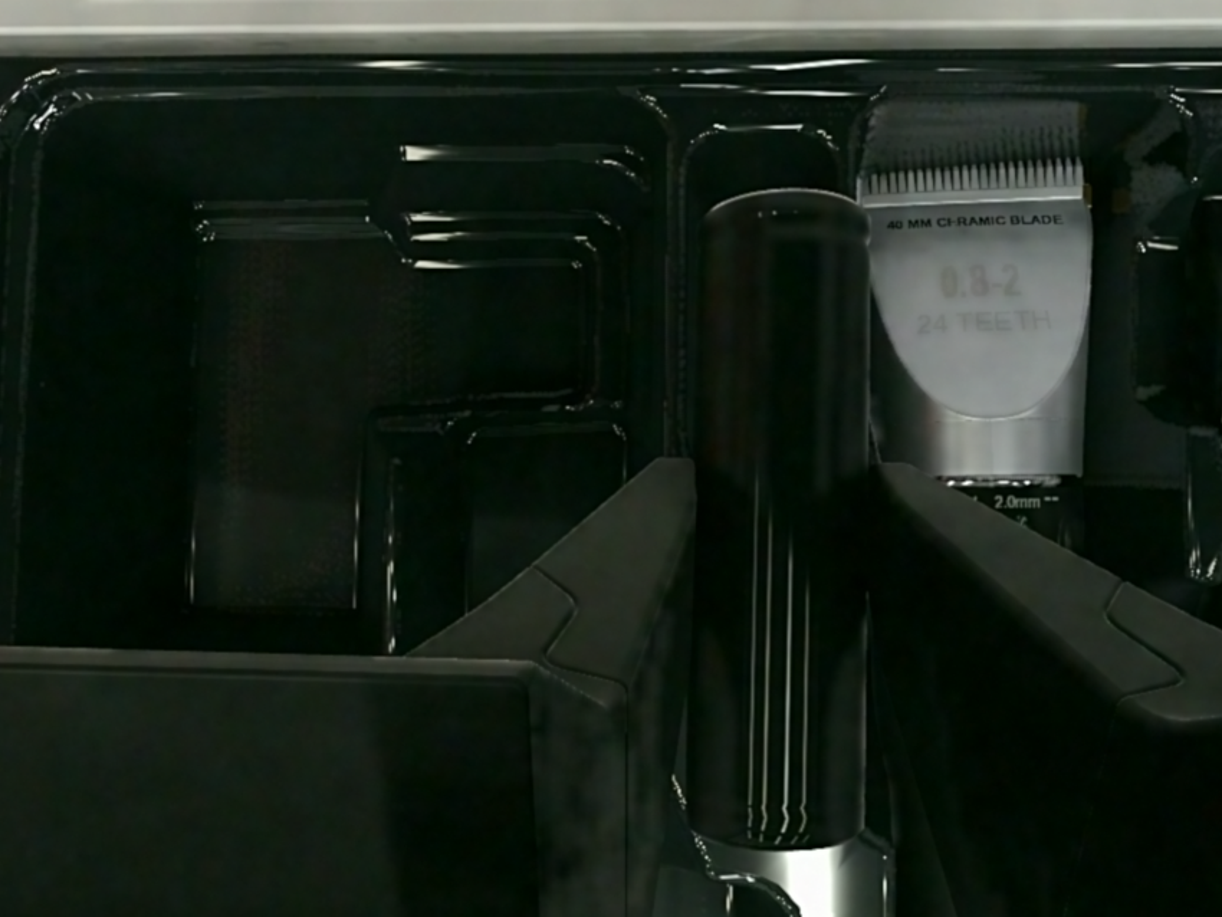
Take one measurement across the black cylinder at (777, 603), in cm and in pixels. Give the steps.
True size ~ 6.6 cm
Edges: (773, 852), (786, 189)
Apparent size = sqrt((786 - 773)**2 + (852 - 189)**2) = 663 px
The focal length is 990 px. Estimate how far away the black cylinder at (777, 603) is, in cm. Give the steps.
Depth = focal length * true size / apparent size = 990 * 6.6 / 663 = 9.9 cm
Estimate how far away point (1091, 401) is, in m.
0.177
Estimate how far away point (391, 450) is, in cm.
17.4
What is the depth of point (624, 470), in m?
0.190
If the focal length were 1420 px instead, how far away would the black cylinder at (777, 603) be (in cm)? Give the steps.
Depth = focal length * true size / apparent size = 1420 * 6.6 / 663 = 14.1 cm
